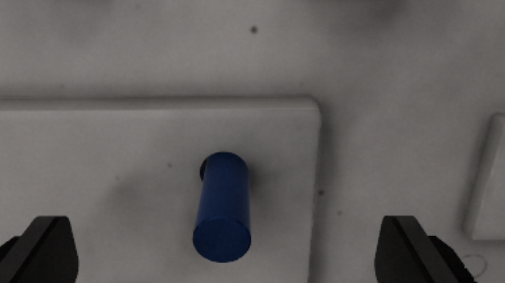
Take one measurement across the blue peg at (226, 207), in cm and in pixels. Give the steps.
Real size: about 1.4 cm
Edge pixels: (198, 207), (249, 207)
Size in the image = 249 - 198 = 51 px
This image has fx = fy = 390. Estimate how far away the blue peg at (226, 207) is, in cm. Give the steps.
Depth = focal length * real size / size in the image = 390 * 1.4 / 51 = 10.7 cm
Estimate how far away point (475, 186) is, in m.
0.148
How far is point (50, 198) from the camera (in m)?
0.140
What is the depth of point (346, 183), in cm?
15.2
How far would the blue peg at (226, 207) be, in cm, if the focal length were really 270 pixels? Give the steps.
Depth = focal length * real size / size in the image = 270 * 1.4 / 51 = 7.4 cm
